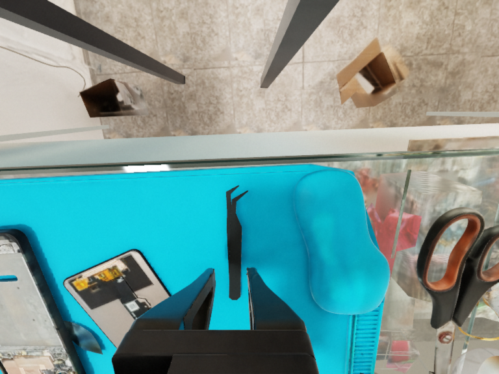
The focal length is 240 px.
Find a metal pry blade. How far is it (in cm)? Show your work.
Location: (76, 336)
Opposite edges: (63, 321), (102, 354)
Span in the image = √((102 - 63)² + (354 - 321)²) = 51 px
Physical span ≈ 4.5 cm
Distance from the camera = focal length · physical span / span in the image = 240 · 4.5 / 51 = 21.2 cm
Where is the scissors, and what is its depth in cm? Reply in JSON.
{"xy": [463, 297], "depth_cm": 19.5}
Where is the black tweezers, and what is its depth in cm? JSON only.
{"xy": [233, 277], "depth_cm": 19.0}
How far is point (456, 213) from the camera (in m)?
0.172
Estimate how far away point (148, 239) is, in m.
0.182
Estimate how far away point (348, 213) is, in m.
0.169
